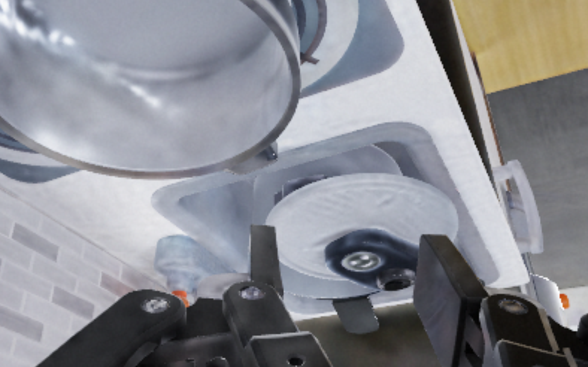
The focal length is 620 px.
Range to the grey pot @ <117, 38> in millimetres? 275
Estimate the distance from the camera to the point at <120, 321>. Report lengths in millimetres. 111
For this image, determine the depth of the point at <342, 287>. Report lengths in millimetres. 517
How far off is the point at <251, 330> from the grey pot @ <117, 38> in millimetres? 202
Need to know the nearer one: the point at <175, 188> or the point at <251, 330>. point at <251, 330>
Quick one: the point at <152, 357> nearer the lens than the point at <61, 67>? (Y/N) Y.
